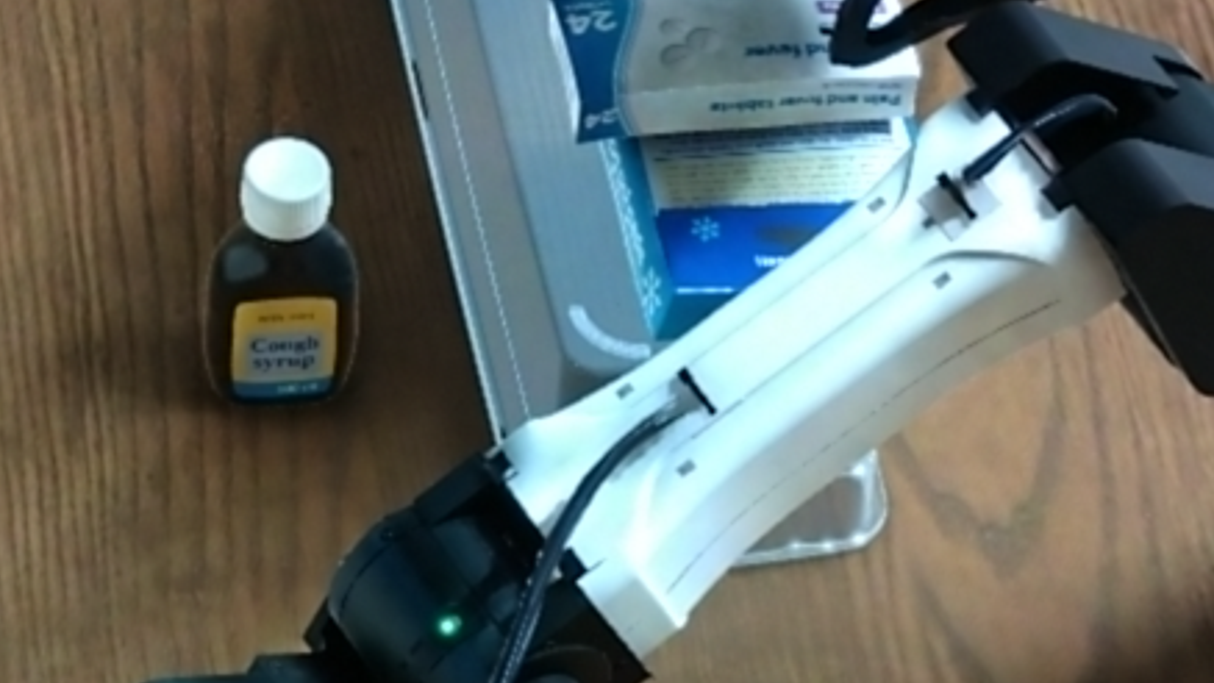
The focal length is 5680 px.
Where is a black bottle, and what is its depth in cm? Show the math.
Pixel: (298, 340)
Endpoints: (202, 310), (357, 310)
Size in pixels = 357 - 202 = 155 px
True size ≈ 5.5 cm
Depth = focal length × true size / size in pixels = 5680 × 5.5 / 155 = 201.5 cm
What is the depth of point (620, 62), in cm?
192.7
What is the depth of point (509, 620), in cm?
163.2
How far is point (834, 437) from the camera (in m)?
1.645
